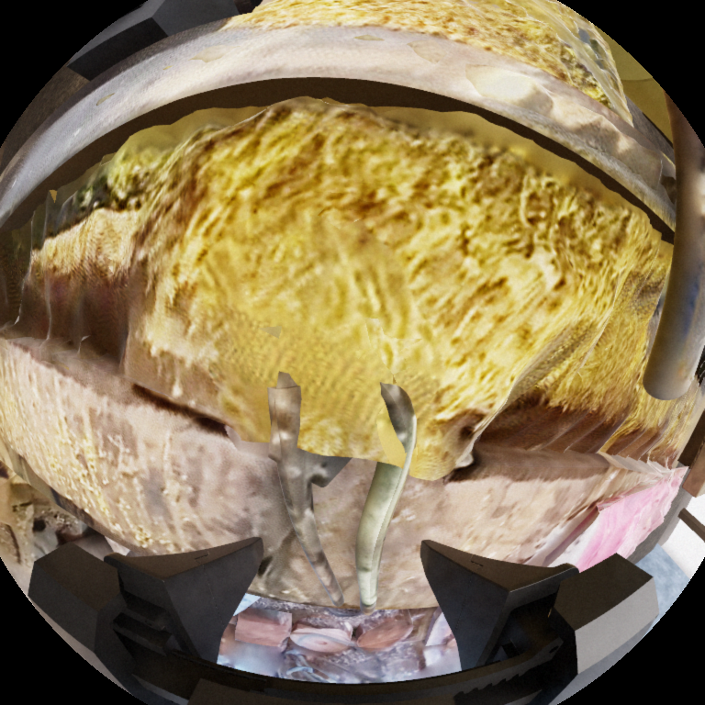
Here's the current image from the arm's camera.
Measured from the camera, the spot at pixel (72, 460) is 145 millimeters away.
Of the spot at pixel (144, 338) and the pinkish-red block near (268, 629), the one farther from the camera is the pinkish-red block near (268, 629).
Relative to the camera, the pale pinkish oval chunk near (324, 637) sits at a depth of 623 millimeters.
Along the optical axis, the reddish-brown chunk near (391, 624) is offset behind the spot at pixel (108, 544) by 157 millimeters.
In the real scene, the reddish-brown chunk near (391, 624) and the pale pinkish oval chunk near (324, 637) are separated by 246 millimeters, point to point.
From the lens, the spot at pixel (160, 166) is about 90 millimeters away.
